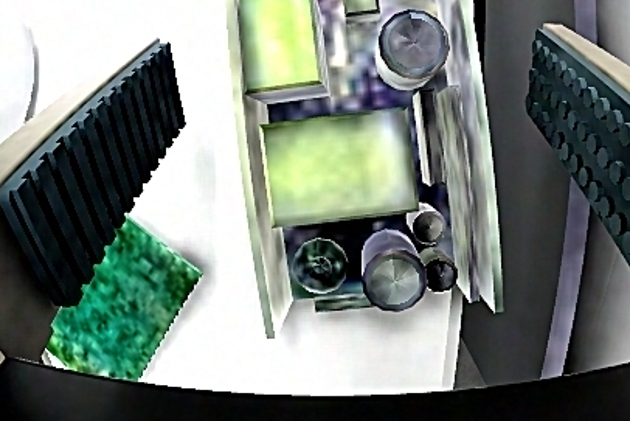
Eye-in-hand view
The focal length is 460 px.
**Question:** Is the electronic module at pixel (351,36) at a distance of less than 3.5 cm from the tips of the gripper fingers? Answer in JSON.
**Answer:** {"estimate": true}

